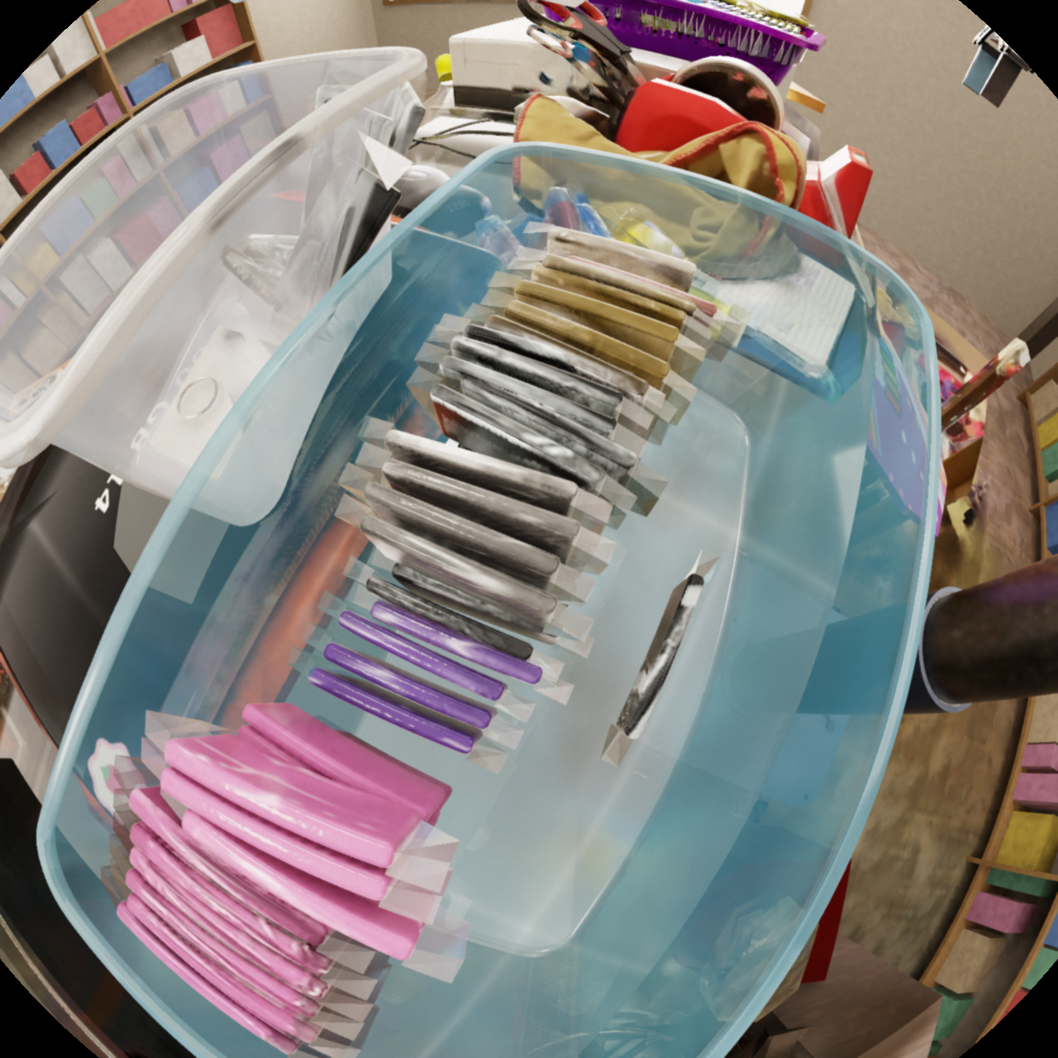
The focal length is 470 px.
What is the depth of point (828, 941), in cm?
63.2
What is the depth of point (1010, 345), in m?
0.528
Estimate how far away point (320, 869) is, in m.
0.081
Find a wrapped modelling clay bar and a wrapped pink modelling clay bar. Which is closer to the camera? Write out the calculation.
Wrapped modelling clay bar: at (479, 534), depth ~ 14.1 cm
Wrapped pink modelling clay bar: at (229, 779), depth ~ 8.6 cm
Depths: 8.6 < 14.1
Closer to the camera: wrapped pink modelling clay bar
